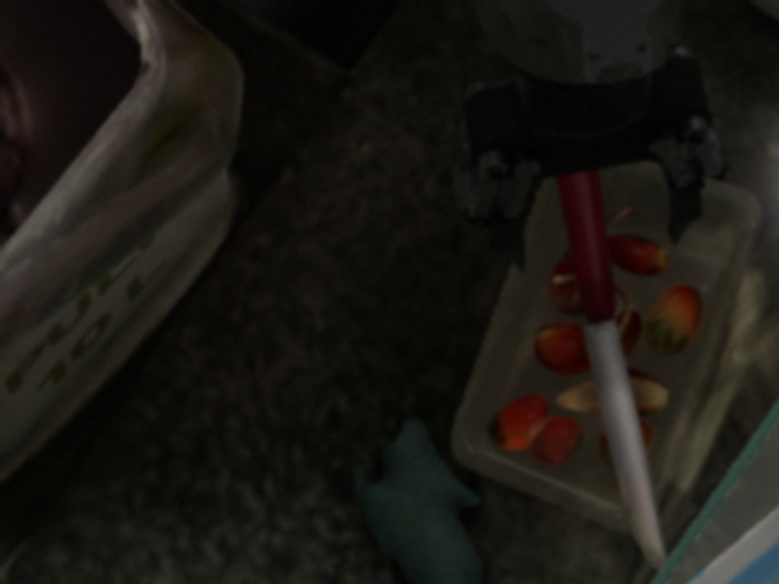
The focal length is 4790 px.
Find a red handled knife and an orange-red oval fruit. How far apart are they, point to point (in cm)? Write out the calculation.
Red handled knife: pixel (596, 299), depth ≈ 192.9 cm
Orange-red oval fruit: pixel (672, 311), depth ≈ 194.8 cm
Difference in the image plane ≈ 3.1 cm
Depth difference = 194.8 - 192.9 = 1.9 cm
Total distance = √(difference in the image plane² + depth difference²) = √(3.1² + 1.9²) = 3.6 cm
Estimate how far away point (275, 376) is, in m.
1.960
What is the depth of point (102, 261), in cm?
176.8
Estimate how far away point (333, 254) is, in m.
1.973
